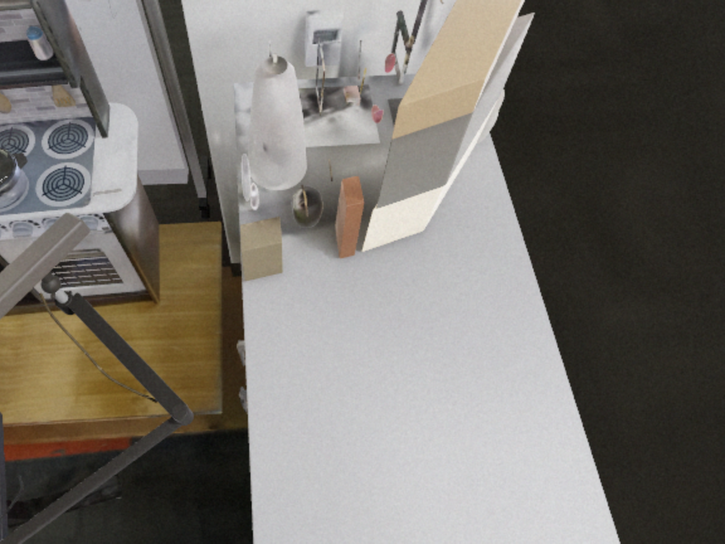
Input: Tell me how wide the small box at x=262, y=253 is. [millimetres] Digits only.
Output: 58
Input: Distance, the brown box at x=348, y=239 to the small box at x=262, y=253? [millimetres] Digits only.
Output: 132
